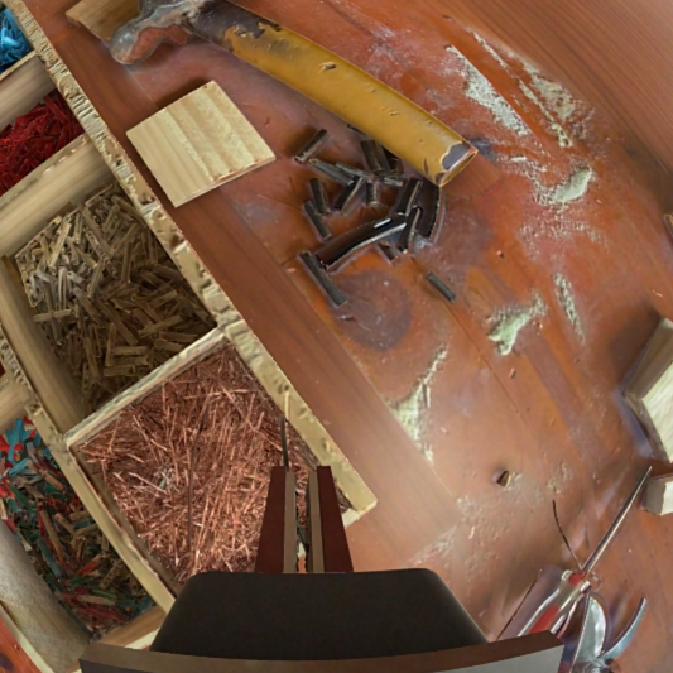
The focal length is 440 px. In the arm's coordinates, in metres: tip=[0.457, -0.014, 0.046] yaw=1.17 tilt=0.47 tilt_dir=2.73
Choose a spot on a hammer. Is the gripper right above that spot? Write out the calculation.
Hammer: at (197, 3)
Where the gripper would land: (300, 491)
Error right in the picture ~ -0.053 m
Error up in the picture ~ 0.230 m
Picture right, in the arm's axes = (cos(yaw), sin(yaw)) = (cos(1.17), sin(1.17)) = (0.390, 0.921)
Picture up, in the arm's axes = (-sin(yaw), cos(yaw)) = (-0.921, 0.390)
Move = error right * picture right + error up * picture up = -0.053 * (0.390, 0.921) + 0.230 * (-0.921, 0.390) = (-0.233, 0.041) m
New position = tip + move = (0.457, -0.014) + (-0.233, 0.041) = (0.224, 0.027) m
Length of the move = sqrt((-0.233)**2 + 0.041**2) = 0.237 m
Lined up (within 0.02 m)? 0.237 >= 0.02, so no
